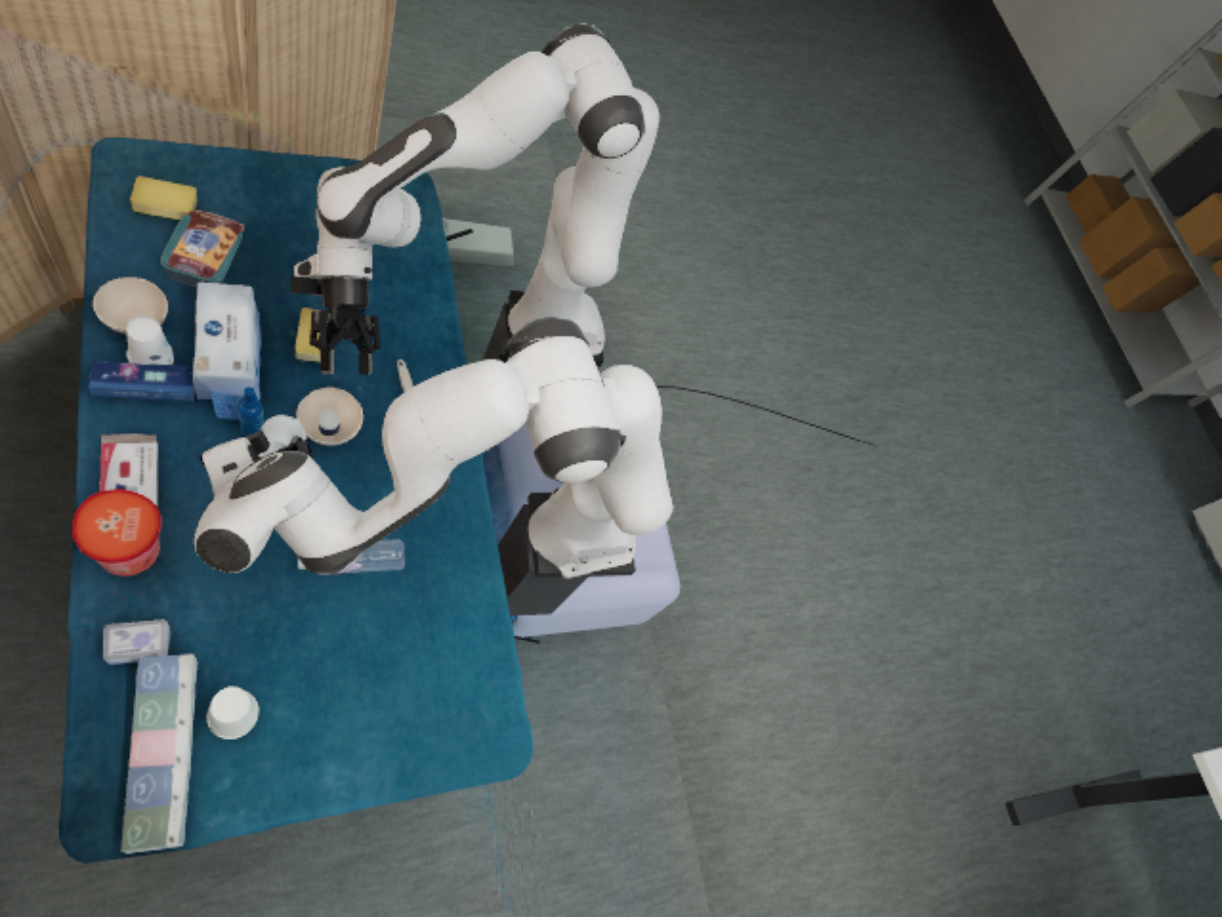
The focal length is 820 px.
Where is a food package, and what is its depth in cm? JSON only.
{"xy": [195, 245], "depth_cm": 156.1}
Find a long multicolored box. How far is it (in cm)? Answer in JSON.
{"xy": [172, 677], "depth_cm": 126.6}
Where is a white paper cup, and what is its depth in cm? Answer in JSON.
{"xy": [226, 723], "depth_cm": 123.0}
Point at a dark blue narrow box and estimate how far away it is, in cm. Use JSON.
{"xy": [163, 379], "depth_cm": 147.0}
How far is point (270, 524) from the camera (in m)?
1.054
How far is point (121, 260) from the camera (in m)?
1.589
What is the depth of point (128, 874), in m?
1.780
